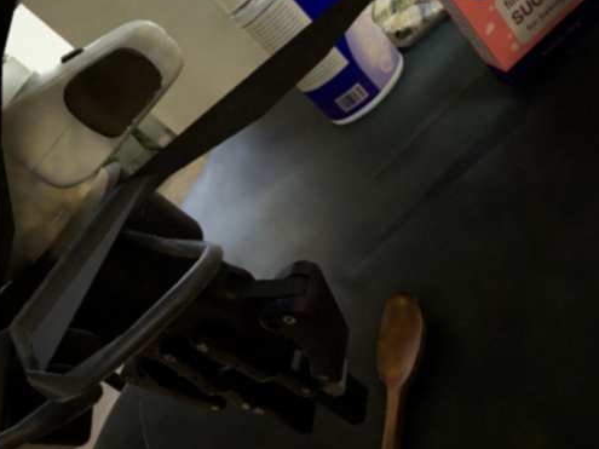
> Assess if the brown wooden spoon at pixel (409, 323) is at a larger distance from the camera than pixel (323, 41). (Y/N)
Y
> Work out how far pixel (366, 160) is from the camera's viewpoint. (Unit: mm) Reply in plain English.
The depth is 607 mm.
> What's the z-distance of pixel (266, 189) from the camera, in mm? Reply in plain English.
About 743 mm.
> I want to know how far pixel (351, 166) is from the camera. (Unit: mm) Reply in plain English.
I'd estimate 621 mm.
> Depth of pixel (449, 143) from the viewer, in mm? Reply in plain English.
The camera is 520 mm from pixel (449, 143).
